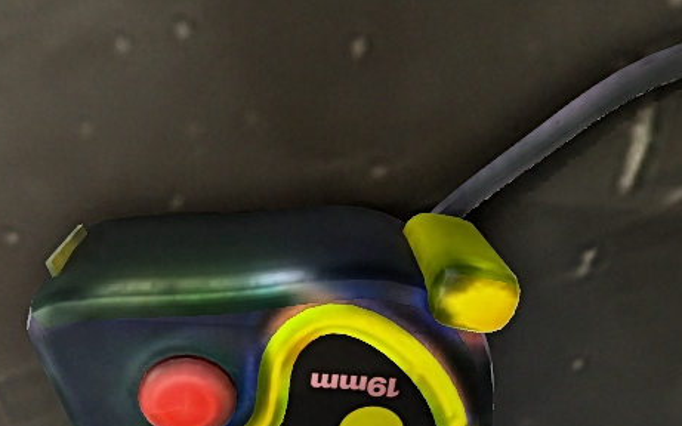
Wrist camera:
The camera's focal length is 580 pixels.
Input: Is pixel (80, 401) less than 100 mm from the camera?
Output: Yes.
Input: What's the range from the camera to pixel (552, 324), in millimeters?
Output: 130 mm from the camera.
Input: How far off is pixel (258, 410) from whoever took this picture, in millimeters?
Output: That's 88 mm.
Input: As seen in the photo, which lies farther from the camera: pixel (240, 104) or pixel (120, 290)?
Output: Farther: pixel (240, 104)
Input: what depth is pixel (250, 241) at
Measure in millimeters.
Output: The depth is 96 mm.
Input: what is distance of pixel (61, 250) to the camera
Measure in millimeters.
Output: Roughly 91 mm from the viewpoint.
